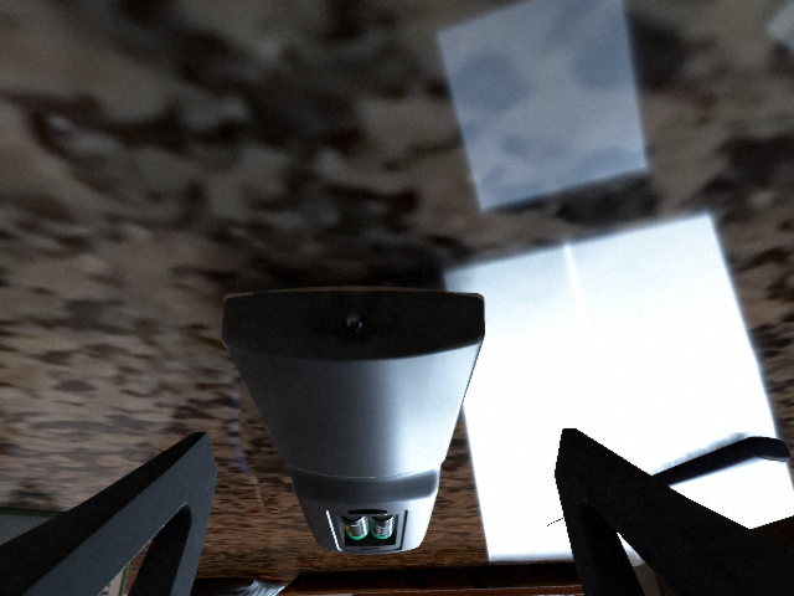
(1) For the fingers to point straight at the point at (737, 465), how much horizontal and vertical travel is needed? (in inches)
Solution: 5.0 inches right; 2.2 inches down
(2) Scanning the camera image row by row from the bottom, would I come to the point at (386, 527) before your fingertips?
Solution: yes
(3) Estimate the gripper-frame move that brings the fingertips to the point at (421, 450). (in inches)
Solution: 0.3 inches right; 0.5 inches down; 0.6 inches forward
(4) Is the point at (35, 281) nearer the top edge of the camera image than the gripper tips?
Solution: yes
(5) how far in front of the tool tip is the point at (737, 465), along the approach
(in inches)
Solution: 2.1 inches
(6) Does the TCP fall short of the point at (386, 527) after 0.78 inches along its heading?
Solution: yes
